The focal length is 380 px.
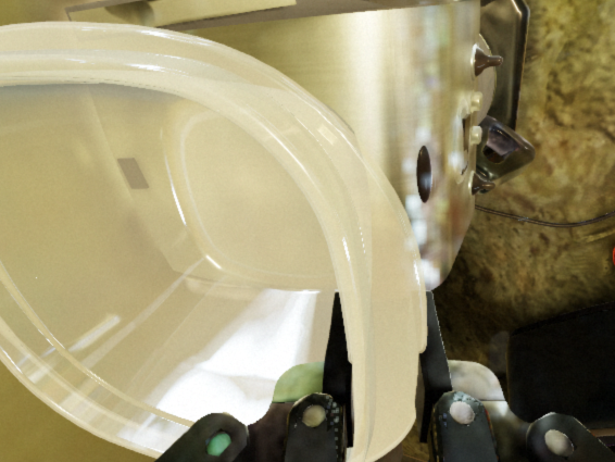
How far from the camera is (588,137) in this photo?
40.1 centimetres

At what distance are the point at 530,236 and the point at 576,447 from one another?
0.512m

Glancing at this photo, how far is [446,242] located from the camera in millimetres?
222

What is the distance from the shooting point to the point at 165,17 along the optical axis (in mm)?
204

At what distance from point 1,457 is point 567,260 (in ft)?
1.957

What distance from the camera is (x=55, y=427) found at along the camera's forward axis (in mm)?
291

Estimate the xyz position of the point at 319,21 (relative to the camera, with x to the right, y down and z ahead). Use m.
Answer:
(0.009, -0.090, 0.164)

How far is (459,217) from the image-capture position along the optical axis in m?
0.245

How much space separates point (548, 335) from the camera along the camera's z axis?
514 mm

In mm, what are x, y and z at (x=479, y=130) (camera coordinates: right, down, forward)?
(123, -69, 245)

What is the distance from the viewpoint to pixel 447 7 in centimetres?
16.7

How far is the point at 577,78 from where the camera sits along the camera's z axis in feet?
1.251
